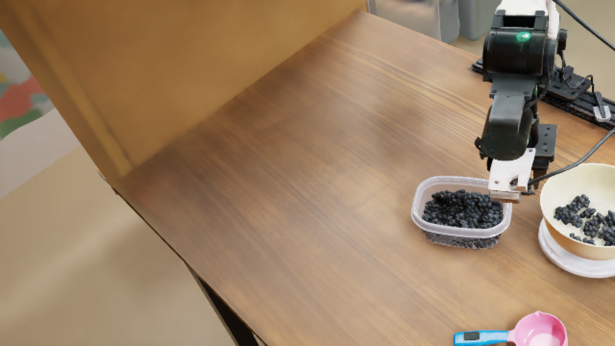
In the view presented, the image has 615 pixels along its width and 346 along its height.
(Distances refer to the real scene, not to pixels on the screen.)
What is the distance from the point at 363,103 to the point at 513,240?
0.481m

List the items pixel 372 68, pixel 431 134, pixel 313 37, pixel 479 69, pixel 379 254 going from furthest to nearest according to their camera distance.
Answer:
pixel 313 37, pixel 372 68, pixel 479 69, pixel 431 134, pixel 379 254

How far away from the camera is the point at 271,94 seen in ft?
4.787

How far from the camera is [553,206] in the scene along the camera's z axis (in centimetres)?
101.5

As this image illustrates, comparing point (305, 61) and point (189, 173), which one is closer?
point (189, 173)

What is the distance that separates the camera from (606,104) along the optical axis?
1.190m

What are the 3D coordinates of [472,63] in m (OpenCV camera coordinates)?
(0.376, -0.249, 1.384)

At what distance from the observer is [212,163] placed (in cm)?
133.7

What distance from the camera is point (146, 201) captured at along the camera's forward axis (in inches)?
51.19

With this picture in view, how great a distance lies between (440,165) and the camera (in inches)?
47.12

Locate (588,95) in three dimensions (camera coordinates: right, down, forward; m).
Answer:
(0.567, -0.156, 1.224)

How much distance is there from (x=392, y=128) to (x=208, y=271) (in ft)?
1.603

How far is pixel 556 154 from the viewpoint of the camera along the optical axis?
1.156 metres

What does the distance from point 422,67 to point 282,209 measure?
49.2 centimetres

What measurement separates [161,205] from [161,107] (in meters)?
0.227

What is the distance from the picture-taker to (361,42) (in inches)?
60.05

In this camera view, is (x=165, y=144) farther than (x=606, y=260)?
Yes
